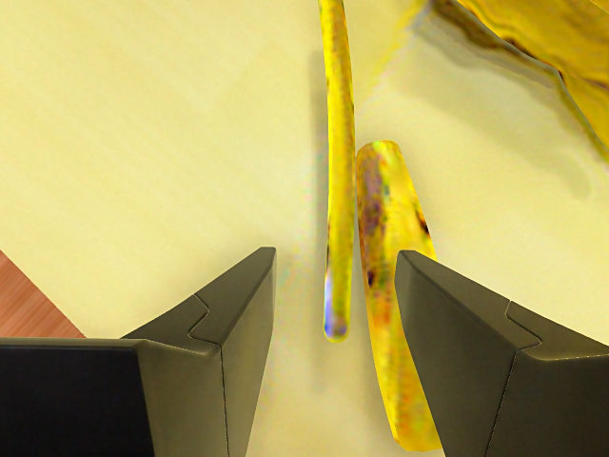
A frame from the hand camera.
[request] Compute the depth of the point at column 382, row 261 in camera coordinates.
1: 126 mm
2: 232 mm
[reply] 1: 126 mm
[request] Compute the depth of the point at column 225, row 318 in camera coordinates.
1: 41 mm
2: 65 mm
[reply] 2: 65 mm
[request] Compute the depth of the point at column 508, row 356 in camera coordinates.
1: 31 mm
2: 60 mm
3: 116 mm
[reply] 2: 60 mm
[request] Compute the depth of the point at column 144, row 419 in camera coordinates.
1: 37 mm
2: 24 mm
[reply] 1: 37 mm
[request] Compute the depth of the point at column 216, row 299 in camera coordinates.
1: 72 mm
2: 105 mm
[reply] 1: 72 mm
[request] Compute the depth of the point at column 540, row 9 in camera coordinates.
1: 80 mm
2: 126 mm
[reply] 2: 126 mm
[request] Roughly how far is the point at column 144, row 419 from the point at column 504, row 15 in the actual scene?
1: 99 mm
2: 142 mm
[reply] 2: 142 mm
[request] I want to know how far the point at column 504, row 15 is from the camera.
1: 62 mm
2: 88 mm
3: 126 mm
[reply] 3: 126 mm
